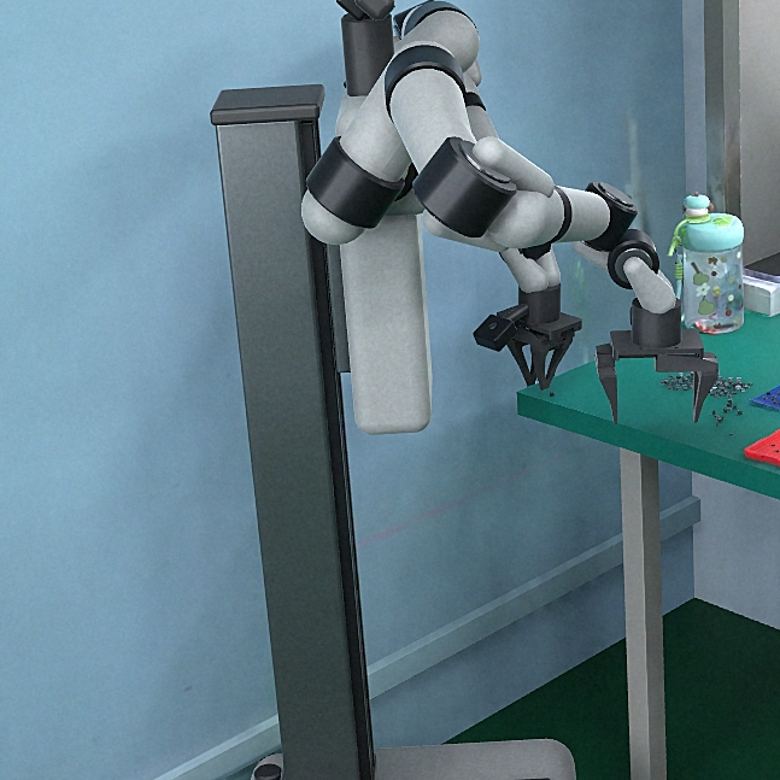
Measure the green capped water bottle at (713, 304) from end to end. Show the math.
Actual span ≈ 12.4 cm
Edges: (712, 253), (714, 335)
Apparent span = √((714 - 712)² + (335 - 253)²) = 82 px
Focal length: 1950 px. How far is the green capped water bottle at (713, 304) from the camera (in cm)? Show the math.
Distance = focal length · actual span / apparent span = 1950 · 12.4 / 82 = 294.9 cm
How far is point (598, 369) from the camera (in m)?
2.222
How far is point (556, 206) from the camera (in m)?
1.987
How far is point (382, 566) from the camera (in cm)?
304.4
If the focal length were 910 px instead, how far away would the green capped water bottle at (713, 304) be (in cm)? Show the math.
Distance = focal length · actual span / apparent span = 910 · 12.4 / 82 = 137.6 cm
